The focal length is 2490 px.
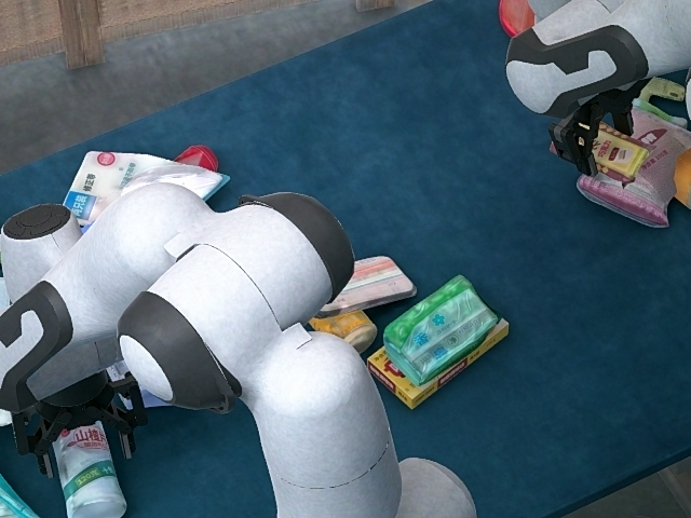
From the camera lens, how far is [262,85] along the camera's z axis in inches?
120.42

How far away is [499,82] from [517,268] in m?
0.281

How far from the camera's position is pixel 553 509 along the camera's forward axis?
2709 mm

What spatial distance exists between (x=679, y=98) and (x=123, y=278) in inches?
43.24

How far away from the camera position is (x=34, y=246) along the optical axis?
2435 millimetres

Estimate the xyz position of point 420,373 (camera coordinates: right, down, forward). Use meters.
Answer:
(0.083, 0.127, 2.741)

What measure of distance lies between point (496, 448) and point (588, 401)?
122 millimetres

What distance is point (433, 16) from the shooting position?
312.3cm

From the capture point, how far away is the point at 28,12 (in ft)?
12.931

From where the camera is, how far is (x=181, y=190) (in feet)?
6.993

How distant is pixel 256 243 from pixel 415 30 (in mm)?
1096

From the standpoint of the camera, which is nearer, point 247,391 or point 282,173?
point 247,391

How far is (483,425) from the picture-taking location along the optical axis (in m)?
2.769

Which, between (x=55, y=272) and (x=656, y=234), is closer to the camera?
(x=55, y=272)

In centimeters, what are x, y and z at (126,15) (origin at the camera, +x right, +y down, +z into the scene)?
(-35.2, -39.3, 401.1)

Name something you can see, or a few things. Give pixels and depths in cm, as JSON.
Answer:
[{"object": "green soft pack", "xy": [435, 342], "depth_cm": 276.1}, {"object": "yellow curry box", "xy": [394, 377], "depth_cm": 278.0}]

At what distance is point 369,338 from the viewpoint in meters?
2.816
